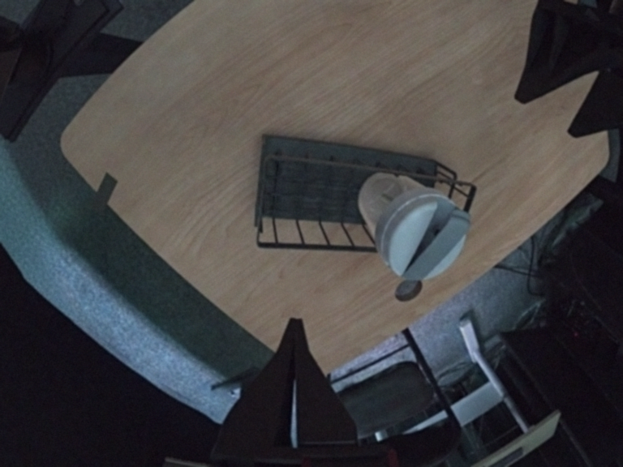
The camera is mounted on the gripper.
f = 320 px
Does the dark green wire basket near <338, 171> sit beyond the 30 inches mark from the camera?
No
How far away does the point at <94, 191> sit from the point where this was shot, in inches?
35.5 inches
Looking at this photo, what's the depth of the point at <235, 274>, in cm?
43.6 centimetres
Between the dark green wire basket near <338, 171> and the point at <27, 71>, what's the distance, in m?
0.372 metres
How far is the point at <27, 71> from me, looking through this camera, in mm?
203 millimetres
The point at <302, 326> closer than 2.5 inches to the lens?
No
